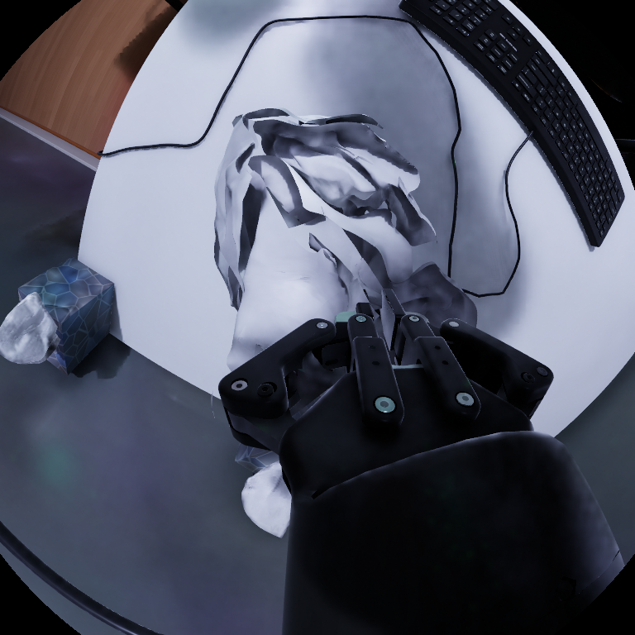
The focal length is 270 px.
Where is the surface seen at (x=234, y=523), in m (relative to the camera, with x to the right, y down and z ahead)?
(-0.120, 0.299, 0.303)

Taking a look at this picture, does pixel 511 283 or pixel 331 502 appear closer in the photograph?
pixel 331 502

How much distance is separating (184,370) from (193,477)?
17.7cm

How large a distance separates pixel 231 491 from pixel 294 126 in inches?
18.21

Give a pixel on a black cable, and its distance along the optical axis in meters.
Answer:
[216, 112], 0.227 meters

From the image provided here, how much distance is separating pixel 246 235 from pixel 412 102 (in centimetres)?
25.2

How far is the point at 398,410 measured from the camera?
2.69 inches

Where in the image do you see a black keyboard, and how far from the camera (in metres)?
(554, 125), 0.189 metres

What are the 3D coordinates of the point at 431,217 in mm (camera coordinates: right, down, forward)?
(134, -118, 287)

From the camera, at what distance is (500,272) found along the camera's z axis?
0.32m

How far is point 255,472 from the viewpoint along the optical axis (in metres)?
0.35

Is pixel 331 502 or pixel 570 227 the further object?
pixel 570 227

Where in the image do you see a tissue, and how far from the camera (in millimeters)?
(35, 323), 185 millimeters

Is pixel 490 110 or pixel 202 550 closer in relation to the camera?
pixel 490 110

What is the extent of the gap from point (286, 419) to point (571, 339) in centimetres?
58.2

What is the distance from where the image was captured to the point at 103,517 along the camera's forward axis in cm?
19.7

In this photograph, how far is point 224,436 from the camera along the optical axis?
415mm

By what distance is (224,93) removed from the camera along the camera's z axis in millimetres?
215

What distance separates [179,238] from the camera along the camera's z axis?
1.003ft

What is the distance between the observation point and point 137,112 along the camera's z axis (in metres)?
0.22
